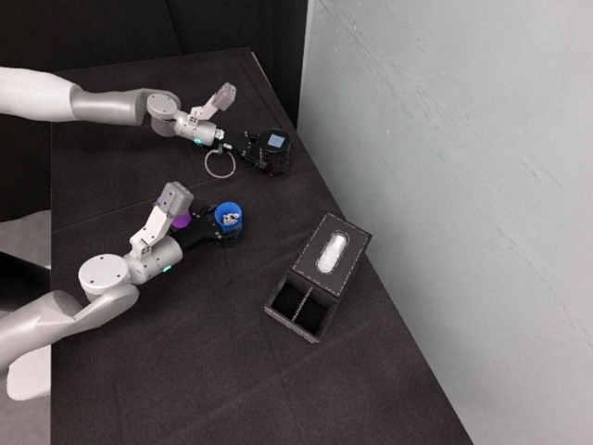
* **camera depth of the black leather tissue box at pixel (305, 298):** 502 millimetres
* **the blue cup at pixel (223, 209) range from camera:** 609 millimetres
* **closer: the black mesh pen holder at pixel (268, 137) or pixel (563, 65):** Pixel (563, 65)
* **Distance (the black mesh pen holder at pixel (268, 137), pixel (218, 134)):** 128 millimetres
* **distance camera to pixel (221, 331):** 547 millimetres
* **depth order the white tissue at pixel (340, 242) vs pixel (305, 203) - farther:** Pixel (305, 203)
